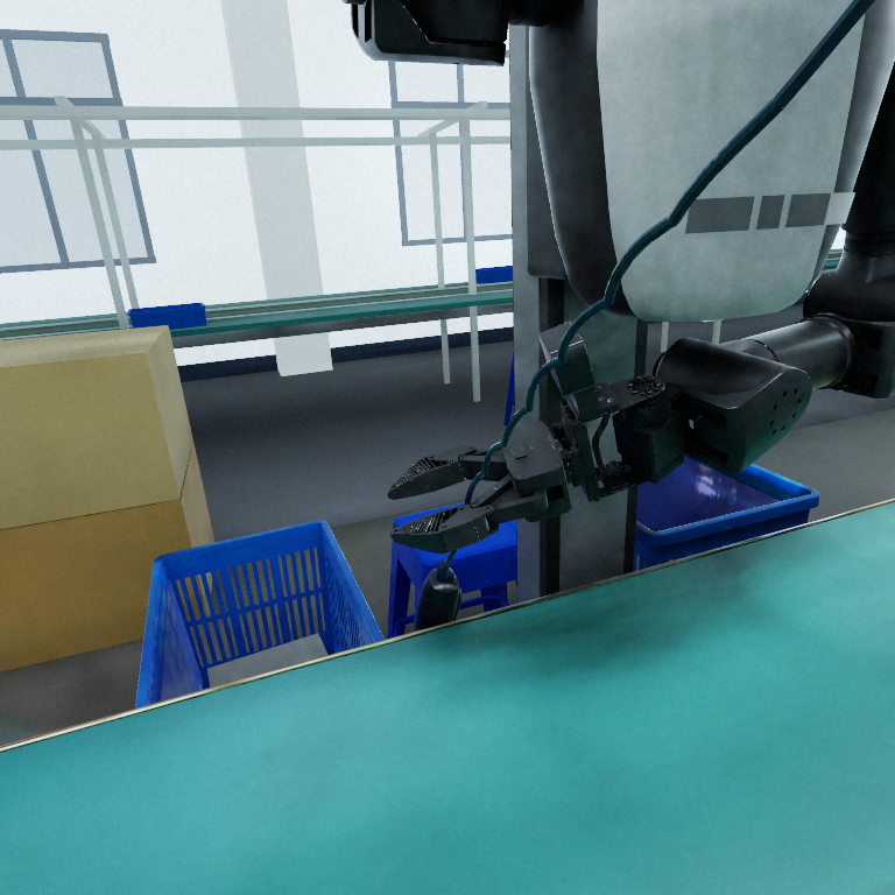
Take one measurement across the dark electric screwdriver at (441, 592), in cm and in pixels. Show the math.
Physical span ≈ 6.4 cm
Opposite edges: (432, 626), (449, 567)
Span in pixels = sqrt((449 - 432)^2 + (626 - 567)^2) = 61 px
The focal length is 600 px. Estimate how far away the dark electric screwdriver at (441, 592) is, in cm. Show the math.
Depth = focal length * physical span / span in pixels = 600 * 6.4 / 61 = 63.0 cm
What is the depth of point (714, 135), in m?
0.426
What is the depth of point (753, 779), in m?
0.441
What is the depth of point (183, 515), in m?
1.701
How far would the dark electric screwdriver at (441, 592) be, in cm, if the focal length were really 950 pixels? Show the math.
Depth = focal length * physical span / span in pixels = 950 * 6.4 / 61 = 99.7 cm
